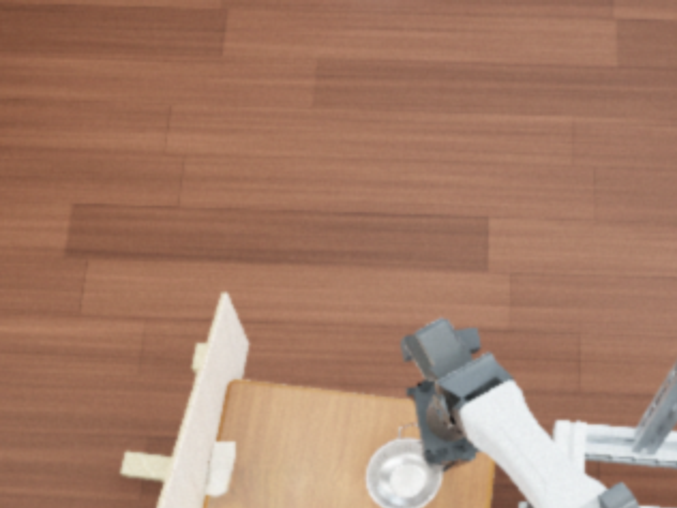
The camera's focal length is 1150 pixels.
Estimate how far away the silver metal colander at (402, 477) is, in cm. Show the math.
Actual size ≈ 9.2 cm
Edges: (377, 450), (426, 503)
Size in the image = √((426 - 377)² + (503 - 450)²) = 72 px
Distance = focal length · actual size / size in the image = 1150 · 9.2 / 72 = 146.9 cm
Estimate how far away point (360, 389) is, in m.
2.205
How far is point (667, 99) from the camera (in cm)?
241.3
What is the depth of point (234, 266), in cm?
229.9
